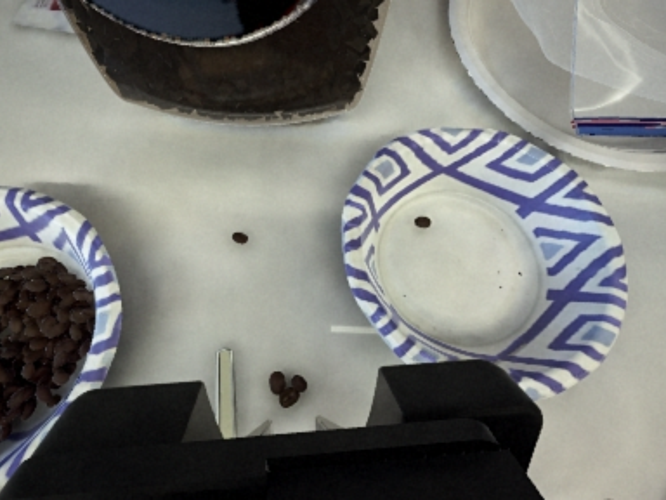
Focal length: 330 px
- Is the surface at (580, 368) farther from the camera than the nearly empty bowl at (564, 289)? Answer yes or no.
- No
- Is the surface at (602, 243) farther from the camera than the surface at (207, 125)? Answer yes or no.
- No
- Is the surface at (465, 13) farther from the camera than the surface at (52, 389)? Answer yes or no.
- Yes
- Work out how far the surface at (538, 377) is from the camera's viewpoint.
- 16.3 cm
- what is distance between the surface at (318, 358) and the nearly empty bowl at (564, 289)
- 14.4 cm
